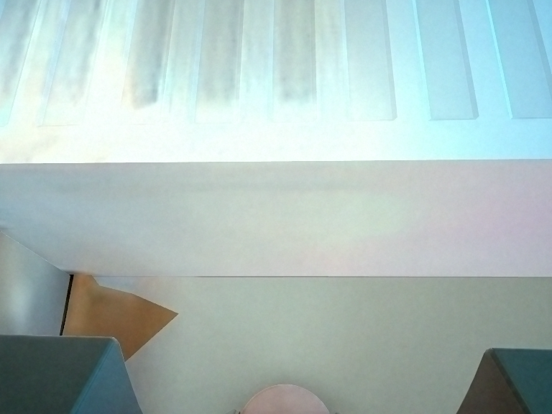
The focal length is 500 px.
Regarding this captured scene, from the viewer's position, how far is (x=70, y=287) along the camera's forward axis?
0.636ft

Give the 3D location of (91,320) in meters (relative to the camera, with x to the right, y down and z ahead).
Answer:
(-0.070, 0.043, 0.189)

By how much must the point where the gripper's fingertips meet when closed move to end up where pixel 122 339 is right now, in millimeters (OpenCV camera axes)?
(-59, -16, 34)

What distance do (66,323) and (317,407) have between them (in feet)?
0.338

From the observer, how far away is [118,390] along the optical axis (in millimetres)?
50

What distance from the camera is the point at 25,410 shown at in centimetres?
4.0

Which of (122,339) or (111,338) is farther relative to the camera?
(122,339)

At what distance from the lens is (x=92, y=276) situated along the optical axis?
0.196m

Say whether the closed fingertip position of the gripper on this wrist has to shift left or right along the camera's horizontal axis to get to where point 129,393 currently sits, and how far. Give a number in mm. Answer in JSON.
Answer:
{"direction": "left", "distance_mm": 17}

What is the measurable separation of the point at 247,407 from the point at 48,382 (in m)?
0.110

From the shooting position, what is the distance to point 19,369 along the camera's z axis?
0.044 meters

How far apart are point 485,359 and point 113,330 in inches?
6.45

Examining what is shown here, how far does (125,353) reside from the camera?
18.3 centimetres

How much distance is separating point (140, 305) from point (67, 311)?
28 mm

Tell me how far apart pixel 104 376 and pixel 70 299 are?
0.529 feet

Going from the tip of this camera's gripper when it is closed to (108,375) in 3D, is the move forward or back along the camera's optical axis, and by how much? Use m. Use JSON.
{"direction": "back", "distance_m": 0.104}

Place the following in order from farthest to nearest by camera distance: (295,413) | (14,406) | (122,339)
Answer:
(122,339), (295,413), (14,406)

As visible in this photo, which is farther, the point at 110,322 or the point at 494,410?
the point at 110,322

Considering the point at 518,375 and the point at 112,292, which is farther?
the point at 112,292

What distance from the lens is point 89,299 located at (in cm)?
19.2

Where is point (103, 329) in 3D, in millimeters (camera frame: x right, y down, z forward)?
(-65, 46, 187)

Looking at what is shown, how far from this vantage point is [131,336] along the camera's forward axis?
0.609 ft

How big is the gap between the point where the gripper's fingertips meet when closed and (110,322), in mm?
77

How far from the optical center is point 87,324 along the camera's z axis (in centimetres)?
18.8

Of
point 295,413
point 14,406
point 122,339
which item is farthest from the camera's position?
point 122,339

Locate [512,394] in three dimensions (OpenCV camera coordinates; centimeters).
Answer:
(2.1, 1.6, 4.3)
